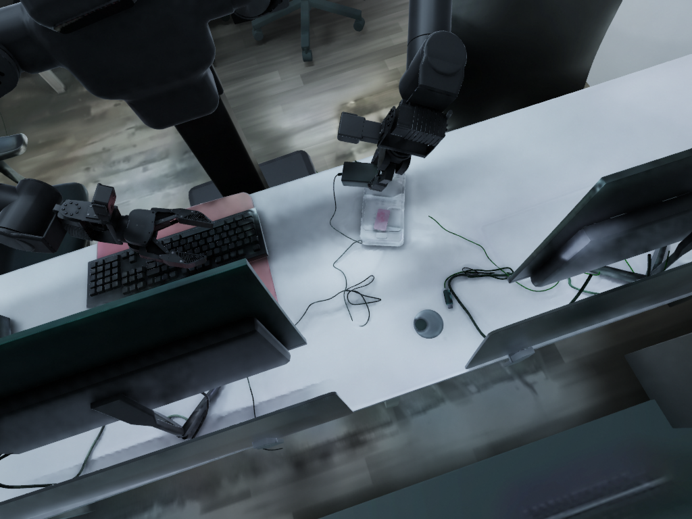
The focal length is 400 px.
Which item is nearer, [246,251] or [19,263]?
[246,251]

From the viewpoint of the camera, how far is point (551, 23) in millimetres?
1106

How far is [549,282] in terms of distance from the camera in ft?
2.540

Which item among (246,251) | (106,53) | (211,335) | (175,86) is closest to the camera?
(211,335)

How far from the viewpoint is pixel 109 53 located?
0.685 m

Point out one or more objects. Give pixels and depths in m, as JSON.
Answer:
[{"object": "black monitor", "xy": [660, 206], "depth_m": 0.597}, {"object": "pink desk mat", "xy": [244, 204], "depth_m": 1.070}]

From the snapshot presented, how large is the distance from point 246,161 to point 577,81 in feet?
3.464

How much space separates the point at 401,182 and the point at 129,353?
0.714 m

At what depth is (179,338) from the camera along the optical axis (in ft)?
1.962

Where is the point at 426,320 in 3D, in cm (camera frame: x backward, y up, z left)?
(-90.0, -13.7, -18.1)

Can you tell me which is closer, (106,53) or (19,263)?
(106,53)

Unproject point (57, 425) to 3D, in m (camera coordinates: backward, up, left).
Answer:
(-0.679, -0.281, 0.488)

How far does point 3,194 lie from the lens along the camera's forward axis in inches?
29.23

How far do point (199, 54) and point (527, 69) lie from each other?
3.111ft

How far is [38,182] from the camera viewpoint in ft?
2.518

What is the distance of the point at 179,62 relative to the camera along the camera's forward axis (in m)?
0.743

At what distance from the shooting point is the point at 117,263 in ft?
3.317

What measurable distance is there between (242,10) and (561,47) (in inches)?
36.09
